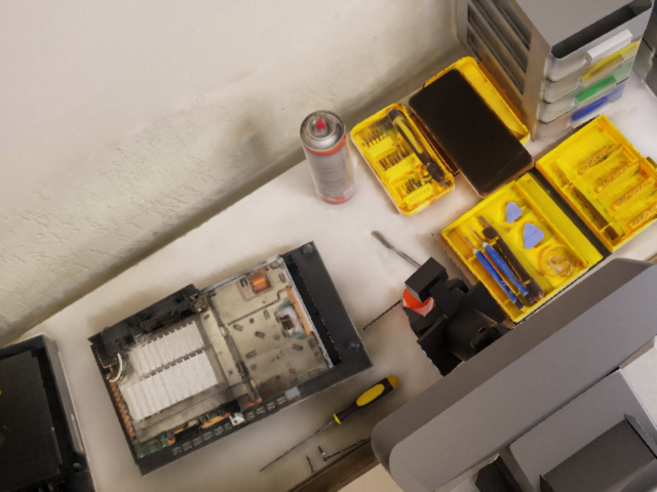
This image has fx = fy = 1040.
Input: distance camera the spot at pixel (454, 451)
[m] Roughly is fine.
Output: 0.5 metres
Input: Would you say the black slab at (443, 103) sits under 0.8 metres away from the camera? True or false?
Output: false
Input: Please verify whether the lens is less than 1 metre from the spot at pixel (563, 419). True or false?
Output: true
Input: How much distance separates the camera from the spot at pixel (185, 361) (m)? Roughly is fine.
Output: 1.2 metres
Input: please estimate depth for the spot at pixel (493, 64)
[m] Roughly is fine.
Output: 1.3 metres
